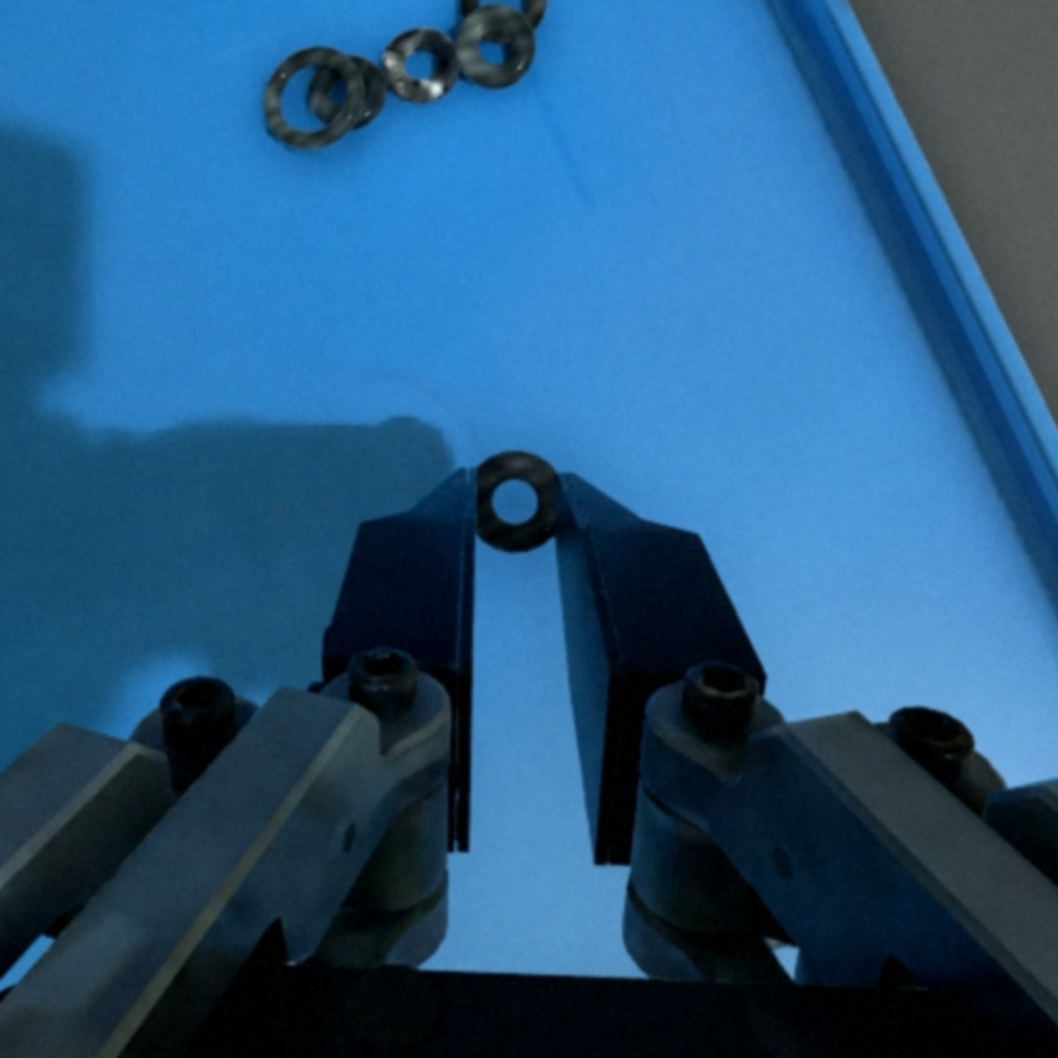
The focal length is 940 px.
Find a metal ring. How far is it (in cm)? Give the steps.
Pixel: (509, 534)
Edge pixels: (513, 553), (516, 450)
Apparent size = sqrt((516 - 513)^2 + (553 - 450)^2) = 103 px
Real size ≈ 1.5 cm
Distance from the camera = focal length * real size / apparent size = 940 * 1.5 / 103 = 13.7 cm
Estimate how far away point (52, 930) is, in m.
0.05
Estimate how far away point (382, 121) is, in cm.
17.5
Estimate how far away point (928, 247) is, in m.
0.16
